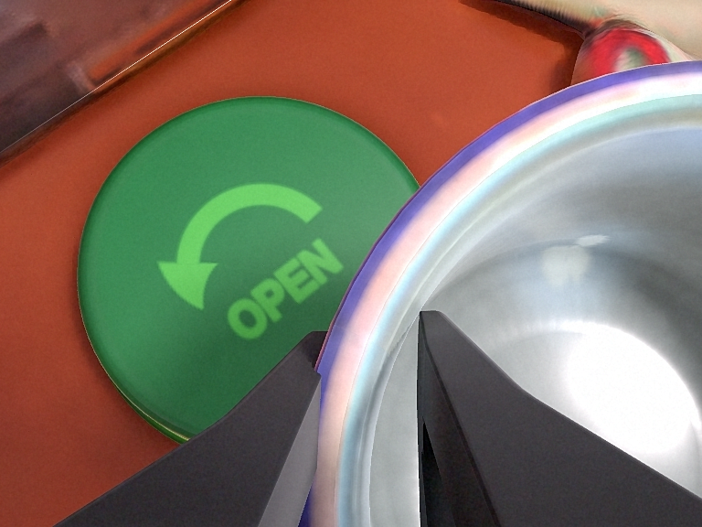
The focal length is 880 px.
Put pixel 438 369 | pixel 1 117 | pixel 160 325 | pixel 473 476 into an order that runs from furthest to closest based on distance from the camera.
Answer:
pixel 1 117 > pixel 160 325 > pixel 438 369 > pixel 473 476

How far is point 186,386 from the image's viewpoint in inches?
9.30

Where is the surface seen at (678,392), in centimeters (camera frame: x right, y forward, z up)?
(6.2, 16.3, -2.4)

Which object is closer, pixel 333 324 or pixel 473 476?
pixel 473 476

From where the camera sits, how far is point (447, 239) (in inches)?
3.88

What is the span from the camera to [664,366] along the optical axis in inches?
6.45

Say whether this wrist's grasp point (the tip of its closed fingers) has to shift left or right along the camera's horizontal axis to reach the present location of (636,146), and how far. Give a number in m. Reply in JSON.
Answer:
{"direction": "right", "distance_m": 0.032}

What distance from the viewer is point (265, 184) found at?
24.8 cm

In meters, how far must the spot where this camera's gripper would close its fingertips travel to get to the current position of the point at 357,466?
0.02

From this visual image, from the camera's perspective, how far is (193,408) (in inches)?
9.26

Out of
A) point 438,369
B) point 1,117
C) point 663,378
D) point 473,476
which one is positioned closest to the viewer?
point 473,476

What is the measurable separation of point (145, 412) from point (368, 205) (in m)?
0.08

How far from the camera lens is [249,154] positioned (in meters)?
0.25

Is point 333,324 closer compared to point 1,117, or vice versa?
point 333,324

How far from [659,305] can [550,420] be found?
0.11 m

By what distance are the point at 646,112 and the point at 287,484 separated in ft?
0.20

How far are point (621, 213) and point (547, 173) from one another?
39mm

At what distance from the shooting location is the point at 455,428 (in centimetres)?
7.0

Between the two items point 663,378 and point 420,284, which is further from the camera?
point 663,378

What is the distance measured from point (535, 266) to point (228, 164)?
0.369 ft

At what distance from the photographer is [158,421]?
0.24 m

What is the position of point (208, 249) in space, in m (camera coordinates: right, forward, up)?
(-0.039, 0.244, 0.004)

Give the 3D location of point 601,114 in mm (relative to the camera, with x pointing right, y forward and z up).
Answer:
(28, 99, 17)

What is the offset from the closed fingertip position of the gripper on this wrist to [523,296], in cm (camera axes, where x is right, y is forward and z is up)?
(3.0, 5.1, 0.6)

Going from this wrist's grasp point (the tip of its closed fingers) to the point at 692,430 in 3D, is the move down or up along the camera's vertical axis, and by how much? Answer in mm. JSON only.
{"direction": "down", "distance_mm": 18}

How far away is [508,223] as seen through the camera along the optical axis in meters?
0.12
